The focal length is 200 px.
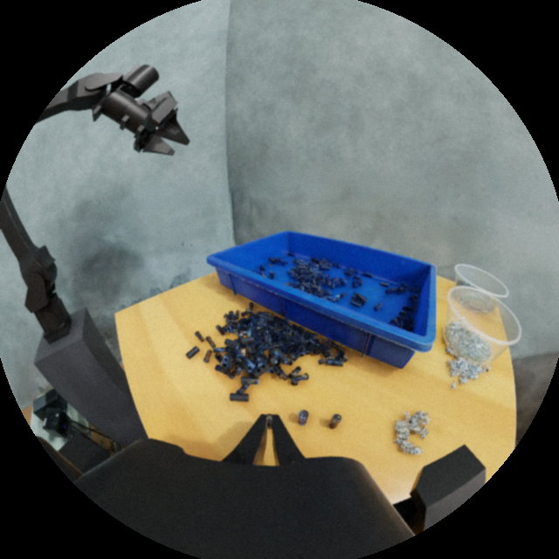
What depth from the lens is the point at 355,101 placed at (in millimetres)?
361

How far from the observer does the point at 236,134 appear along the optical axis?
72.0 centimetres

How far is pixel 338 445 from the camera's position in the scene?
0.123m

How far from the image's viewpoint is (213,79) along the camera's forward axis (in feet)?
1.899

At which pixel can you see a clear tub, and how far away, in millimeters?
(486, 332), 192 millimeters

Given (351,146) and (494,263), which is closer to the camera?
(494,263)

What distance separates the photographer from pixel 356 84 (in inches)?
12.88

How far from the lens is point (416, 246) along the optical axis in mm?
418

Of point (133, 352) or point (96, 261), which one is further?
point (96, 261)

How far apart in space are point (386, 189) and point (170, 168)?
80.3cm

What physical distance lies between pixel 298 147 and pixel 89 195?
788mm

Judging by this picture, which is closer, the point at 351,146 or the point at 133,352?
the point at 133,352

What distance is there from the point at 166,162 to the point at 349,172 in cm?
71.1

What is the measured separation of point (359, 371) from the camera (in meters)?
0.194

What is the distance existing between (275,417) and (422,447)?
0.144 m

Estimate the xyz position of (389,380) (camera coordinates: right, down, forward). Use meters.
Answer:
(0.120, 0.111, 0.177)

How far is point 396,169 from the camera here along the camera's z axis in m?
0.381

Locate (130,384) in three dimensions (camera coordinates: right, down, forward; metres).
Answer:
(-0.176, 0.125, 0.167)
